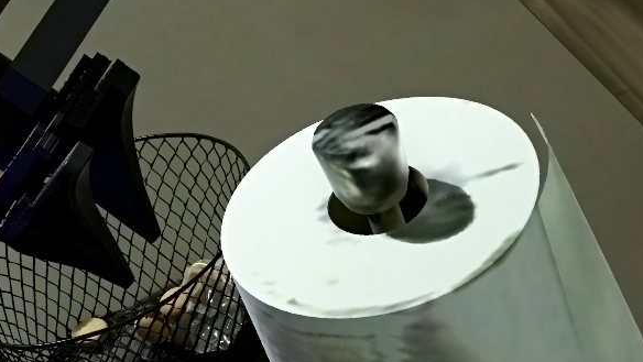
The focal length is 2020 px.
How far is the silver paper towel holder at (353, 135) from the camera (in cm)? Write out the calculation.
Actual span ≈ 3.3 cm
Edge pixels: (331, 187), (405, 151)
Span in pixels = sqrt((405 - 331)^2 + (187 - 151)^2) = 82 px
Distance from the camera = focal length * actual span / span in pixels = 2020 * 3.3 / 82 = 81.3 cm
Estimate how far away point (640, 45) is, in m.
2.99
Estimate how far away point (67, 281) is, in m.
1.38
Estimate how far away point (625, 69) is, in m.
2.95
